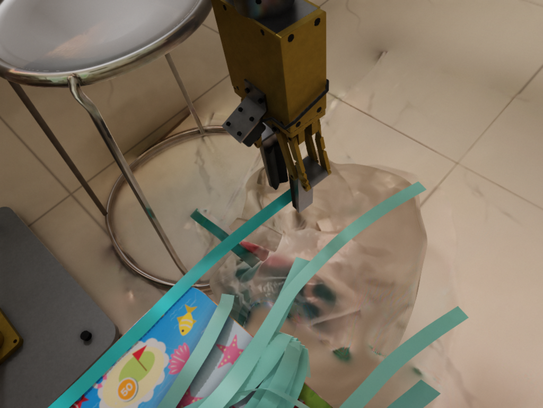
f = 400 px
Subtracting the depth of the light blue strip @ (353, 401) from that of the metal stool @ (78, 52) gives sixty-nine millimetres.
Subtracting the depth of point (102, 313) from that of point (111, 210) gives one hundred fifty-two millimetres.
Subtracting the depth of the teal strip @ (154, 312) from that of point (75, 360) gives two hundred fifty-three millimetres.
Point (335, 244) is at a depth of four hundred thirty-six millimetres.
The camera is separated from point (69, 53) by four hundred twenty-three millimetres.
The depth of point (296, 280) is four hundred sixteen millimetres.
